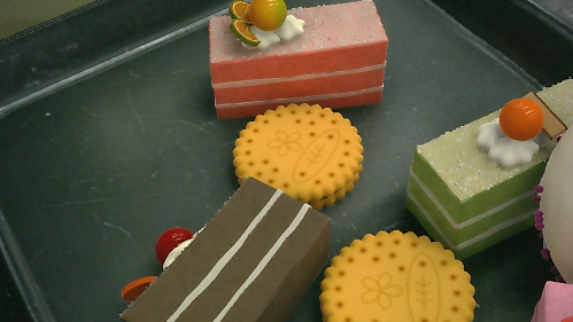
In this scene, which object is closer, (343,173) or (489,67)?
(343,173)

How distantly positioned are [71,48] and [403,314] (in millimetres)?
185

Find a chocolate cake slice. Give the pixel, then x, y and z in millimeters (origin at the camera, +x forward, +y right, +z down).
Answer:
(277, 261), at (226, -3, 31)

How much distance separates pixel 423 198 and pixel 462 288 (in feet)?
0.111

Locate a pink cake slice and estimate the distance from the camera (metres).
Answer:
(350, 52), 0.278 metres

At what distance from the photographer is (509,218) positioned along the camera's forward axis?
0.243 meters

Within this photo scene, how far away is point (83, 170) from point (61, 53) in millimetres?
61

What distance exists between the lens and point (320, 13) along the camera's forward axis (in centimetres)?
28.9

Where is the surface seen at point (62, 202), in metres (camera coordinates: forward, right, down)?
(0.277, -0.084, 0.015)

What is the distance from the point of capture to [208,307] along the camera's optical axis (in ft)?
0.713

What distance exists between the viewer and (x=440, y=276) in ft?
0.765

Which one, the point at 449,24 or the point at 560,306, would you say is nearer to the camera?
the point at 560,306

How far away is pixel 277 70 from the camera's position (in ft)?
0.921

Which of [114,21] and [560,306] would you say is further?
[114,21]

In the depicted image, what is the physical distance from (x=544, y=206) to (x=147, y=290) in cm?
11.9

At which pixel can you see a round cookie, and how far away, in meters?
(423,319), 0.224 meters

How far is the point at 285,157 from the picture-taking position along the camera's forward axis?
27.1 cm

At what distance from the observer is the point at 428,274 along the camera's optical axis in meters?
0.234

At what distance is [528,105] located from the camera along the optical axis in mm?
226

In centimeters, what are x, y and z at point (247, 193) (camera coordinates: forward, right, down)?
(24.2, -1.3, 1.0)
